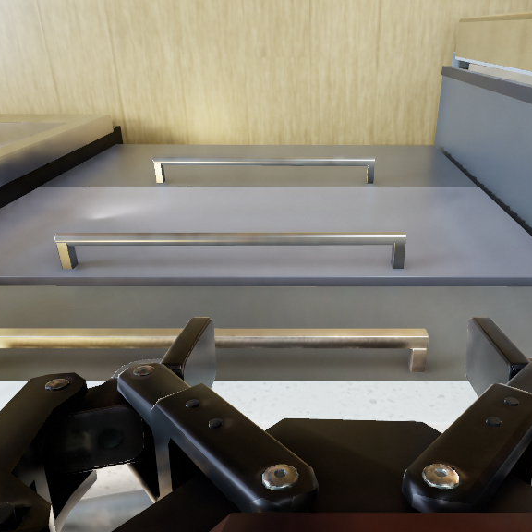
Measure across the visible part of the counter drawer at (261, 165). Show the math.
Real size ≈ 65.8 cm
Opposite edges: (77, 165), (456, 165)
Size in the image = 456 - 77 = 379 px
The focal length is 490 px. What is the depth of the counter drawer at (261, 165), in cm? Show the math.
Distance = focal length · real size / size in the image = 490 · 65.8 / 379 = 85.1 cm
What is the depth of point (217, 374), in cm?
33.8
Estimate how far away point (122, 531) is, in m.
0.078
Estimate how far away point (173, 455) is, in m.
0.100
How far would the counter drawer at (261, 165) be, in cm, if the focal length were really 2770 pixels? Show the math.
Distance = focal length · real size / size in the image = 2770 · 65.8 / 379 = 480.9 cm
